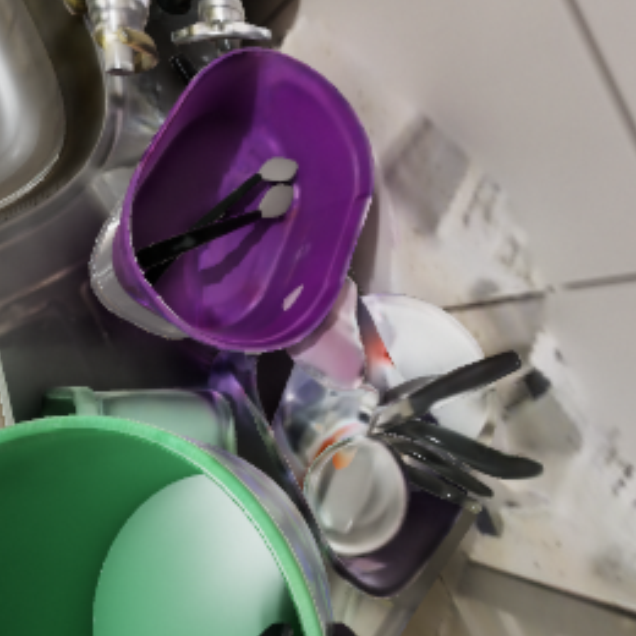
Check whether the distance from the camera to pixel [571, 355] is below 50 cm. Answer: yep
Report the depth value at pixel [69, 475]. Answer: 14.8 cm
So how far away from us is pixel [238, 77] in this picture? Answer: 31.4 cm
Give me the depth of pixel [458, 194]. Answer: 35.0 cm
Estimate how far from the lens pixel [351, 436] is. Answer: 38.2 cm
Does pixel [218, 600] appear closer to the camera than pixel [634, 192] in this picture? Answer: yep
